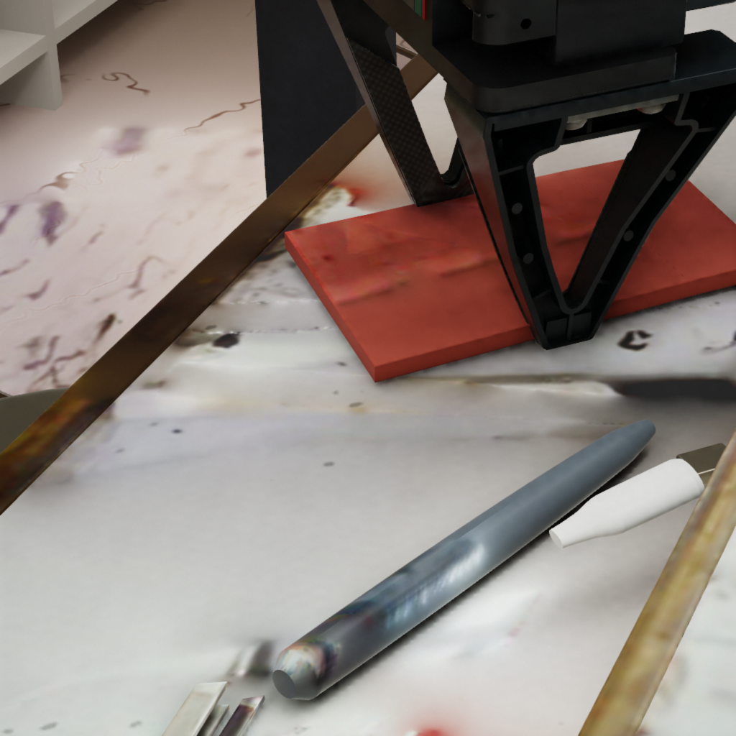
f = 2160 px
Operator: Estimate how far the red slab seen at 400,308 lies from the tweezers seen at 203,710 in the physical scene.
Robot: 152 mm.
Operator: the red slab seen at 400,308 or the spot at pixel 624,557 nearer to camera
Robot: The spot at pixel 624,557.
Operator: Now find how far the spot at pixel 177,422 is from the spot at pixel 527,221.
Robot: 91 mm.
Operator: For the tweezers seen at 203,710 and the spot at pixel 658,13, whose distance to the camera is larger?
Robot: The spot at pixel 658,13.
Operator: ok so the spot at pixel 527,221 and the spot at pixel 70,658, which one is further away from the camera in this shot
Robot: The spot at pixel 527,221.
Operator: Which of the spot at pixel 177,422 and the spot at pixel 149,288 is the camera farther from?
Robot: The spot at pixel 149,288.
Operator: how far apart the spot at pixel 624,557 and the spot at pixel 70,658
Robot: 113 mm.
